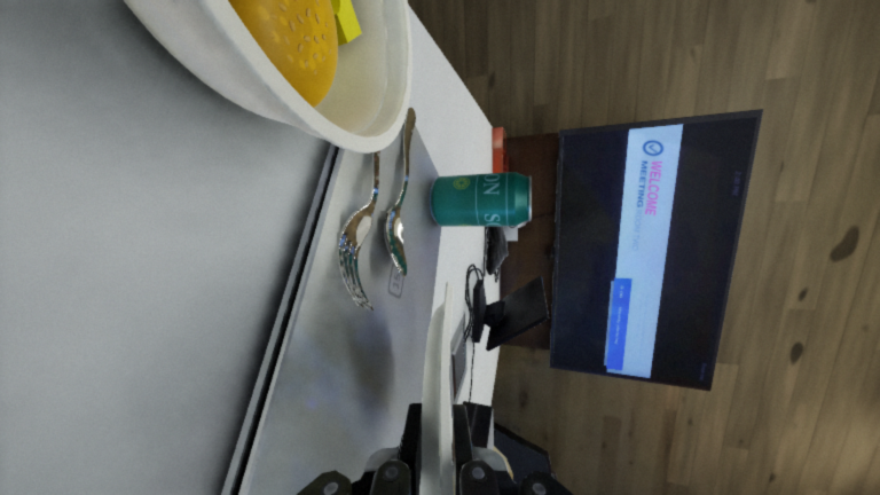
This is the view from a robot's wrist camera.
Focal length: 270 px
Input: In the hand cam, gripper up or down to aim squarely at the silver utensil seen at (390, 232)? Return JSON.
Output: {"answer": "up"}
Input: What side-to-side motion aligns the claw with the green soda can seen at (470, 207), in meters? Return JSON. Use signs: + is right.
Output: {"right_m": 0.037}
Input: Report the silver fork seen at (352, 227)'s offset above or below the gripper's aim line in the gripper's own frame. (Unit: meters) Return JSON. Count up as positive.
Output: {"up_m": 0.099}
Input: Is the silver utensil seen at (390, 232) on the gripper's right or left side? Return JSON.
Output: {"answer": "left"}
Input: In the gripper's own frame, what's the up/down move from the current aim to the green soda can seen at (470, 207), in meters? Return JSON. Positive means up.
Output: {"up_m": 0.126}
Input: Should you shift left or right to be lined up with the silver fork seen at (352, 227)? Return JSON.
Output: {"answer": "left"}
